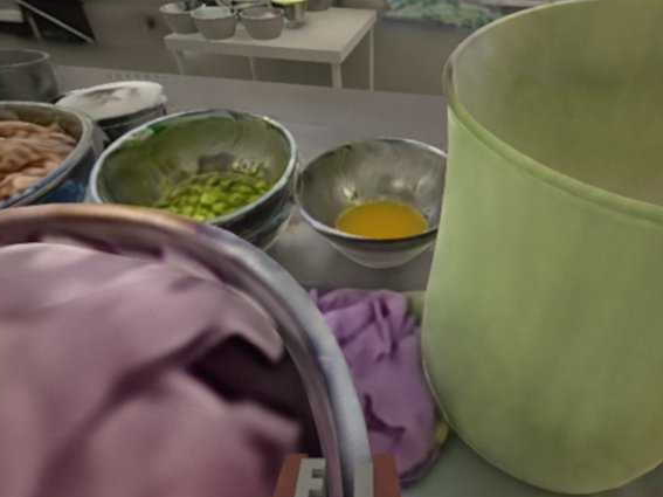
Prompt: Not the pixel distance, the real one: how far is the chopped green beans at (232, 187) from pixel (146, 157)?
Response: 8.3cm

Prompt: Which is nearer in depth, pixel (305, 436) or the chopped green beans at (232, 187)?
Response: pixel (305, 436)

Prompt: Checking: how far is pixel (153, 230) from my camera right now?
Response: 12.7cm

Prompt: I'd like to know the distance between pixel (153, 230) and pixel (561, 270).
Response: 12.9cm

